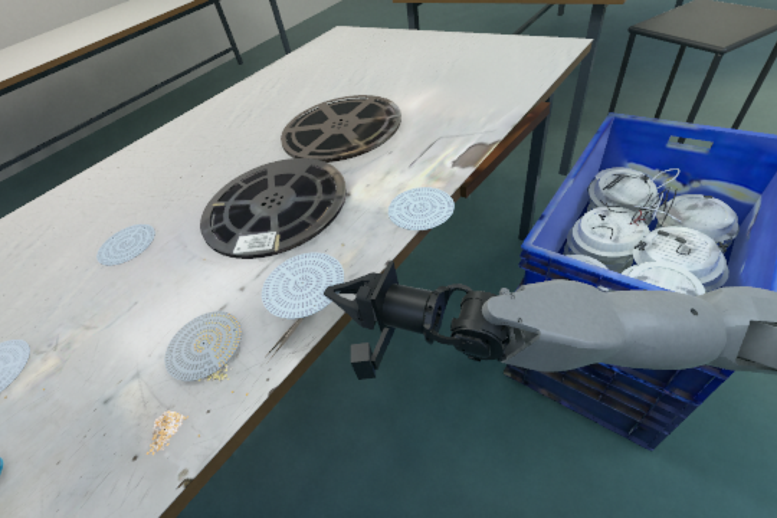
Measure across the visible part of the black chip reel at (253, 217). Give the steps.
Physical size ~ 32.4 cm
Edges: (205, 242), (342, 174)
Size in the image = sqrt((342 - 205)**2 + (242 - 174)**2) = 153 px
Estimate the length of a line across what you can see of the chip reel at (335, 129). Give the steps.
Physical size ~ 32.1 cm
Edges: (282, 143), (401, 113)
Size in the image = sqrt((401 - 282)**2 + (143 - 113)**2) = 123 px
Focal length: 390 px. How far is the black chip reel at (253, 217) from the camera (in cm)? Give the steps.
Depth = focal length * physical size / size in the image = 390 * 32.4 / 153 = 82.6 cm
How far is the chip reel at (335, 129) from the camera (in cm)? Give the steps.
Depth = focal length * physical size / size in the image = 390 * 32.1 / 123 = 101.8 cm
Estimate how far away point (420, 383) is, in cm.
136.0
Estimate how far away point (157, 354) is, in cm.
63.7
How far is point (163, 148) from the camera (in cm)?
116.6
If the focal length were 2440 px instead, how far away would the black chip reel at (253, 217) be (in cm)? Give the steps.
Depth = focal length * physical size / size in the image = 2440 * 32.4 / 153 = 516.7 cm
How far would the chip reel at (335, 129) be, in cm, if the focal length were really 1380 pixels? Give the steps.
Depth = focal length * physical size / size in the image = 1380 * 32.1 / 123 = 360.1 cm
